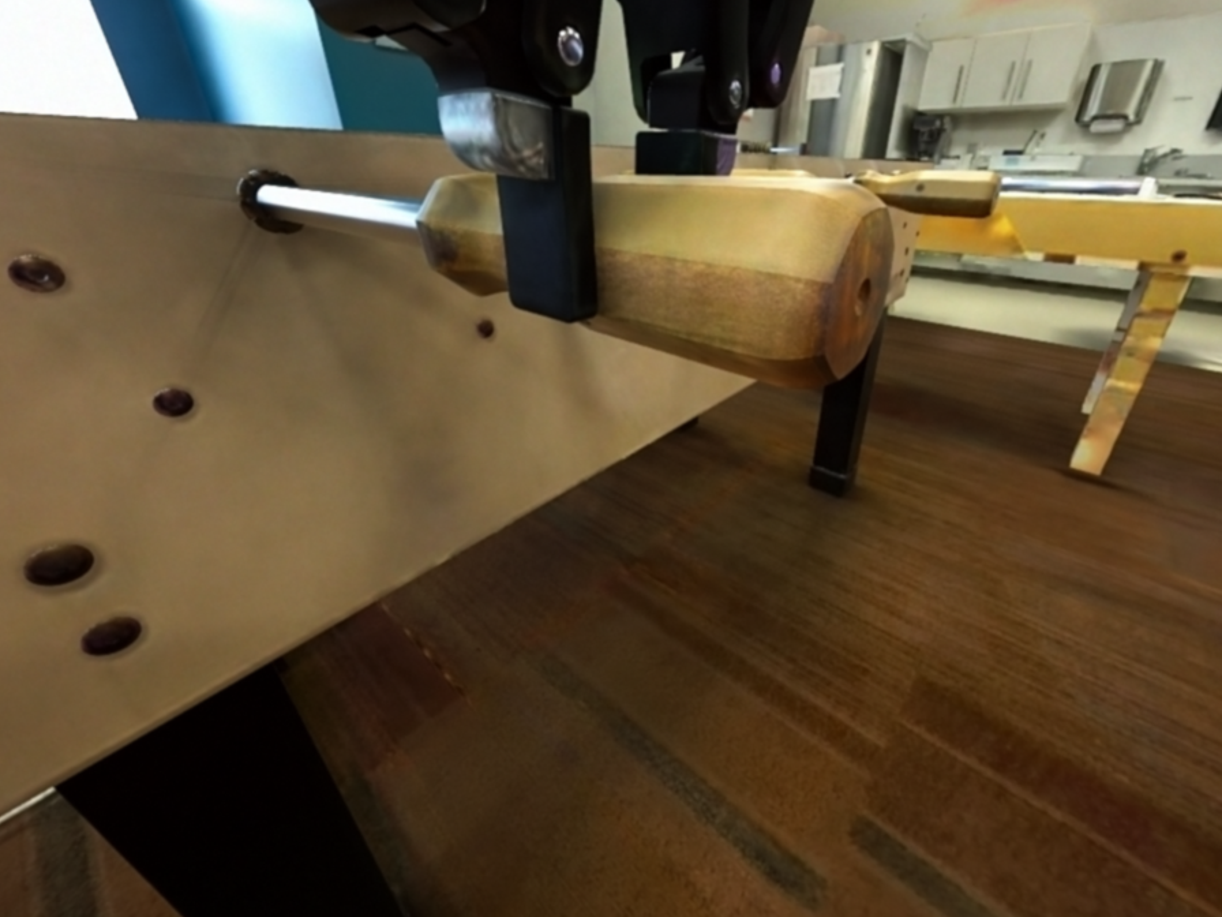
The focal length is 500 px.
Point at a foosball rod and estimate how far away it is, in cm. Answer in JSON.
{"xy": [803, 321], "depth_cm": 7.6}
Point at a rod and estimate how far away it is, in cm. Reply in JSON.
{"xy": [1094, 186], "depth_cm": 70.5}
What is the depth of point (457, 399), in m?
0.36
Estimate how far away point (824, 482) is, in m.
1.43
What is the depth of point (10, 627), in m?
0.22
